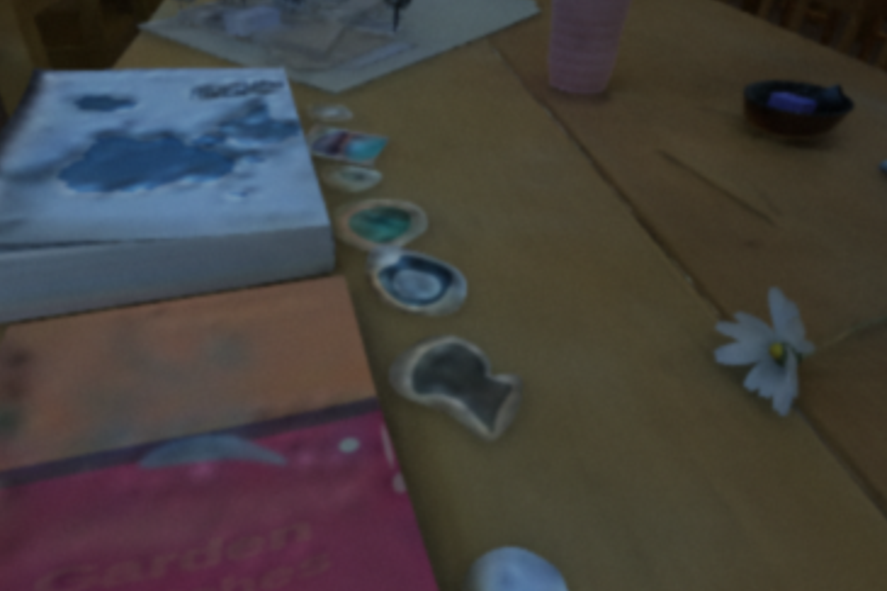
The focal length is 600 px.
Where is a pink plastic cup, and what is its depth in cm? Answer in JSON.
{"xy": [572, 42], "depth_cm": 58.3}
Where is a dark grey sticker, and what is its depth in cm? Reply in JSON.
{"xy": [484, 407], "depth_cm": 27.5}
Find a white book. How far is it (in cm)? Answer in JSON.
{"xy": [193, 200], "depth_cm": 35.6}
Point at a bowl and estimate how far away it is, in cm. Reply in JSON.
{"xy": [754, 115], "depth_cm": 53.4}
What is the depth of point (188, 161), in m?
0.399
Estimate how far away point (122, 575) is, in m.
0.192
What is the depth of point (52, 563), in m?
0.194
